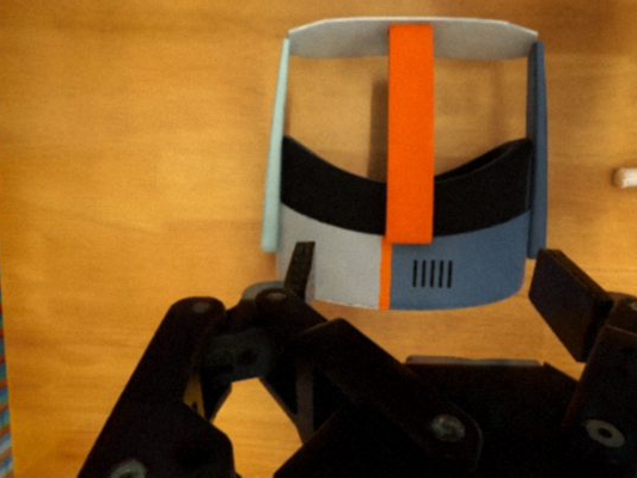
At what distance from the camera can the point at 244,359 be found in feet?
0.378

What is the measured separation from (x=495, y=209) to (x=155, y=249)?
10.06 inches

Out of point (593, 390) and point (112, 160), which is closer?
point (593, 390)

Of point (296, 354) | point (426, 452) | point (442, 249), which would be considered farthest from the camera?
point (442, 249)

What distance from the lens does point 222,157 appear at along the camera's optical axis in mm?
337

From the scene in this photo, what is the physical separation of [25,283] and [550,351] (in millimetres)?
429

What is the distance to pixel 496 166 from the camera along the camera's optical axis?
243 millimetres

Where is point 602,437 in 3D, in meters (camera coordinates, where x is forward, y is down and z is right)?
(0.068, 0.032, 0.046)

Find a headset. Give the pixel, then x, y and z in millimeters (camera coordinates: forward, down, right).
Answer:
(424, 227), at (234, -6, 58)

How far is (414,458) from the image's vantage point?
0.230 feet

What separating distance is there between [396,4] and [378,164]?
114 mm

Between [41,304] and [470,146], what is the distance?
367 mm

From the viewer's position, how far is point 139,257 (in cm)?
35.4

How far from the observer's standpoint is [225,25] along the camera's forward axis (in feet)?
1.055

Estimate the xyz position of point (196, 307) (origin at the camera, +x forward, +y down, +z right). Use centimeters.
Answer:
(11.1, 1.7, -3.1)

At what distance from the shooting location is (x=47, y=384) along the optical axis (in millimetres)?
377

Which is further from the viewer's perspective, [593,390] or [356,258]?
[356,258]

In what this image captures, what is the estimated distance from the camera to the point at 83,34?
13.00 inches
